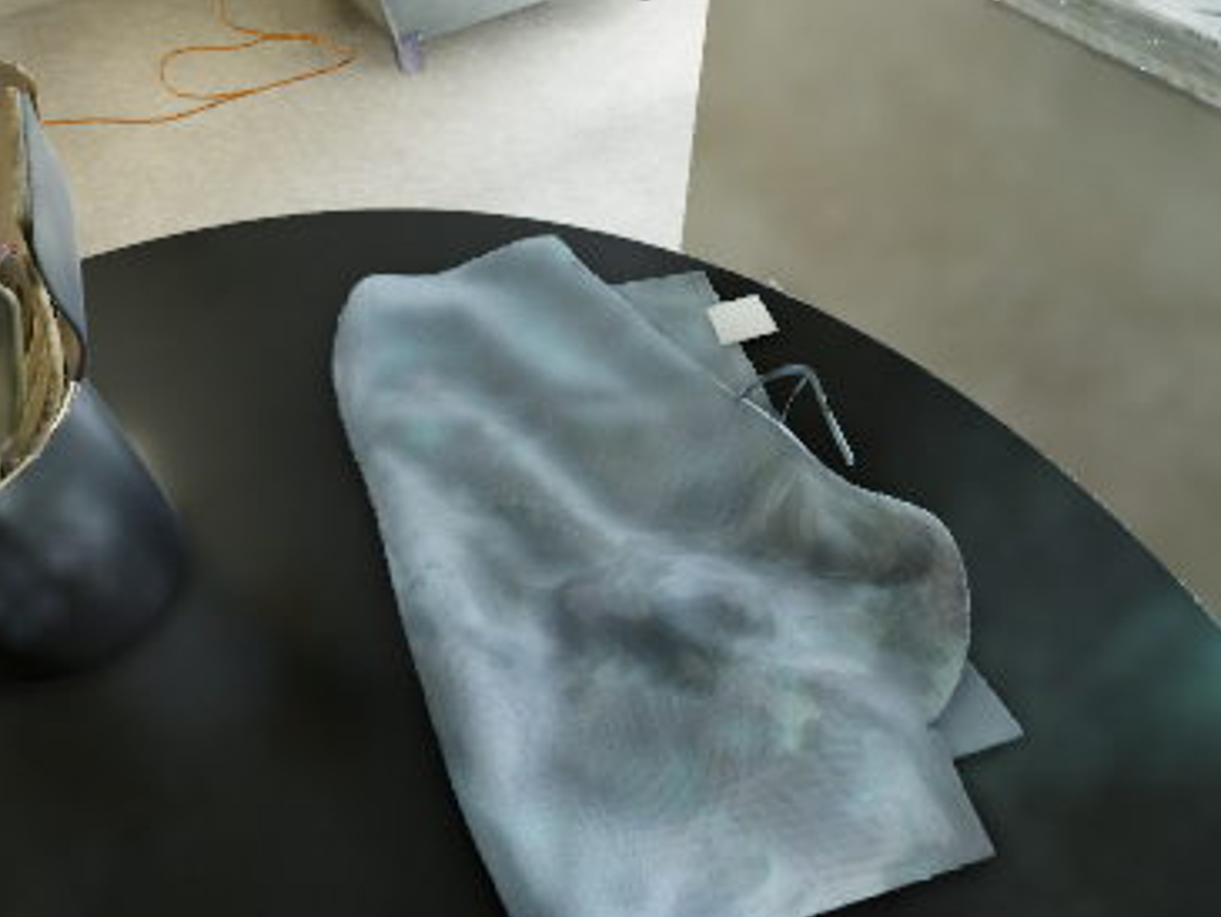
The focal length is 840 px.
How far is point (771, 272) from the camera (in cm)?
117.0
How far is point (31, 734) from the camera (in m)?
0.438
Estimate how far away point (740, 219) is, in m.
1.182
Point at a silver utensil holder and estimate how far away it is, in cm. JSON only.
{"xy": [25, 540], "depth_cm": 37.4}
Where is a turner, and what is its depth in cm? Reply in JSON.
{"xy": [48, 239], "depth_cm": 29.5}
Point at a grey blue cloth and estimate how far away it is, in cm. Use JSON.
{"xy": [627, 721], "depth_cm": 41.5}
